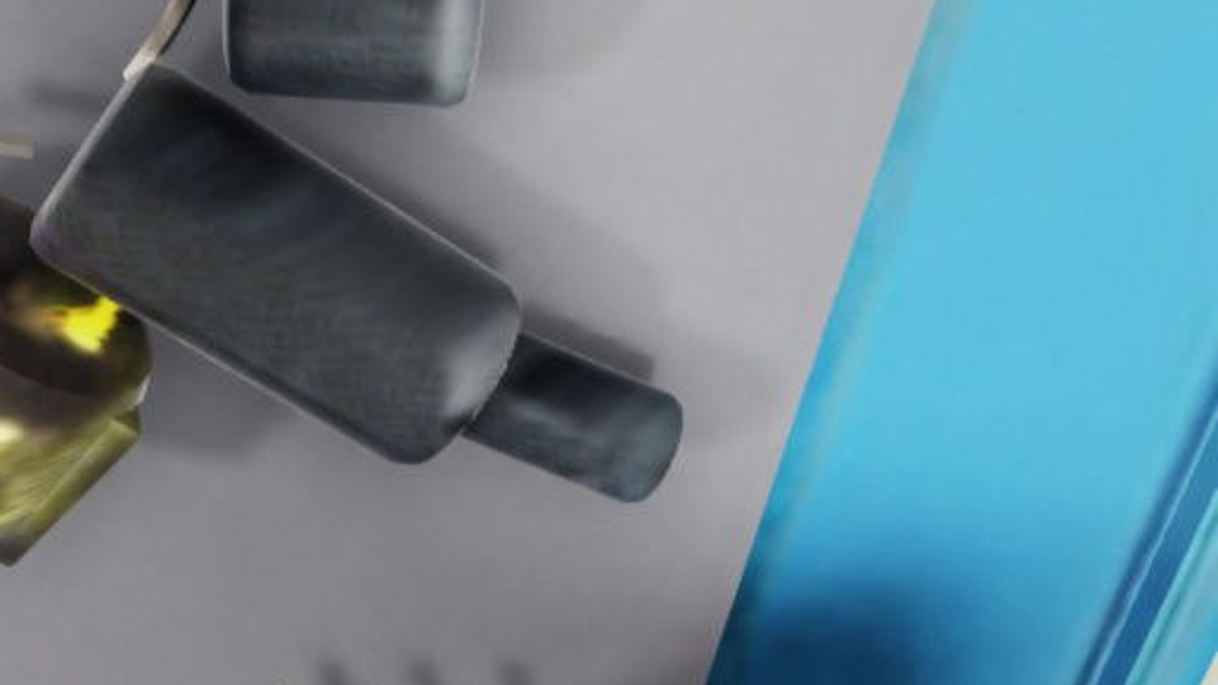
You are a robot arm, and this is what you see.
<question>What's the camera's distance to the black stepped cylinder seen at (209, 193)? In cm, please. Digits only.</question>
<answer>7.2</answer>
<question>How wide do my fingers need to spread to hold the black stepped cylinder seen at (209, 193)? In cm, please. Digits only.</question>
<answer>1.2</answer>
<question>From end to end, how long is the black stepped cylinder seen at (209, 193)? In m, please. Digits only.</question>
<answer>0.036</answer>
